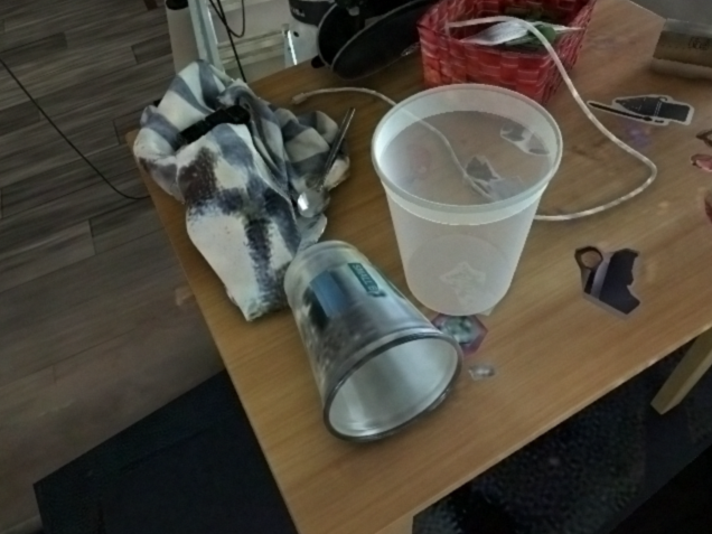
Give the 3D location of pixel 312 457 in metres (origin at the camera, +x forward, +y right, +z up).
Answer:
(0.360, -0.029, -0.129)

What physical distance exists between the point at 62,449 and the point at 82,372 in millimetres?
222

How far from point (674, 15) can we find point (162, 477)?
5.733 ft

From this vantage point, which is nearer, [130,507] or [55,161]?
[130,507]

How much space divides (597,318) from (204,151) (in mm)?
356

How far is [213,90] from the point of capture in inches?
22.45

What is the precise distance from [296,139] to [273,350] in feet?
0.721

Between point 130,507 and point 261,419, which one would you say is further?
point 130,507

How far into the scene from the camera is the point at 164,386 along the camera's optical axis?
1468mm

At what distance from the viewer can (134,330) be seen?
1.595 m

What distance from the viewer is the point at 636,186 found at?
470mm

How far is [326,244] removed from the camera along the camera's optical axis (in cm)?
38.9

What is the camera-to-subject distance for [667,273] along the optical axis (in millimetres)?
412

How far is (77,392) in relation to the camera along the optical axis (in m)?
1.493

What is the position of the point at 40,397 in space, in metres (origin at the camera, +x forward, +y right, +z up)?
(1.497, -0.877, -0.365)

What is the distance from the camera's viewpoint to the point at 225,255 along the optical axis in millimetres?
450

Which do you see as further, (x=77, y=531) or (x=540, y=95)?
(x=77, y=531)
